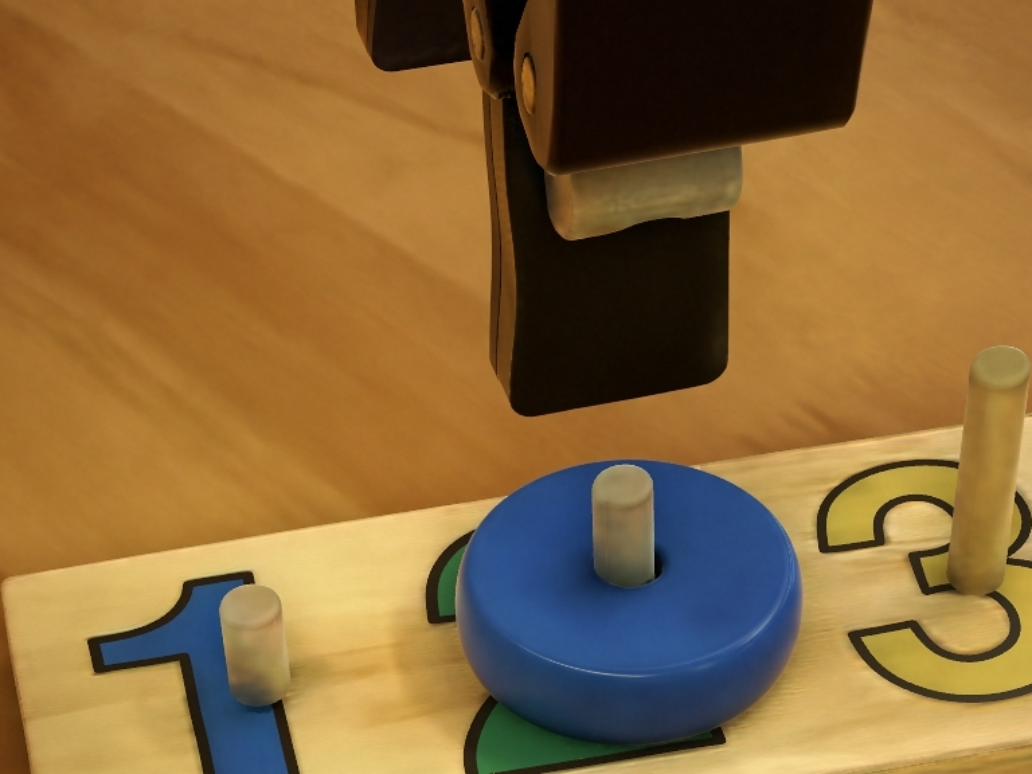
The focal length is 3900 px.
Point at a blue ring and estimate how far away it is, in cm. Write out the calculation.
Pixel: (687, 630)
Endpoints: (455, 602), (803, 602)
Size in the image = 803 − 455 = 348 px
True size ≈ 3.8 cm
Depth = focal length × true size ÷ size in the image = 3900 × 3.8 ÷ 348 = 42.6 cm
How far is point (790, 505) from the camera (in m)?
0.45
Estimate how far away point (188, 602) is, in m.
0.44
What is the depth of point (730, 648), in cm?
41.6
